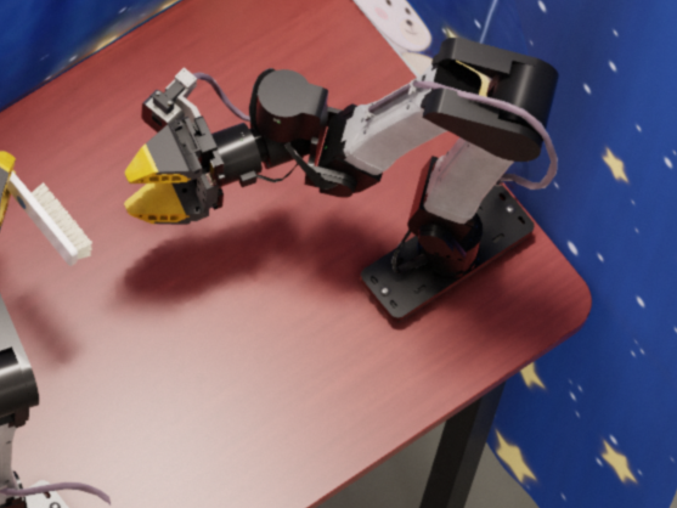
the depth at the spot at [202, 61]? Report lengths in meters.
4.79 meters.
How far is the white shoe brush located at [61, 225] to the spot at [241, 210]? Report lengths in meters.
0.31 meters.
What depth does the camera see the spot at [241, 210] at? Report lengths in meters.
4.72 meters.
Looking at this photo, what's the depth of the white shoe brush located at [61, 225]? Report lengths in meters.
4.47 meters.
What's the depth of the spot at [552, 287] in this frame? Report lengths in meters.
4.72 meters.
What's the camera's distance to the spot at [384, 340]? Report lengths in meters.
4.67 meters.
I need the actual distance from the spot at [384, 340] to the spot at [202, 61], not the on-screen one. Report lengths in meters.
0.39 meters.
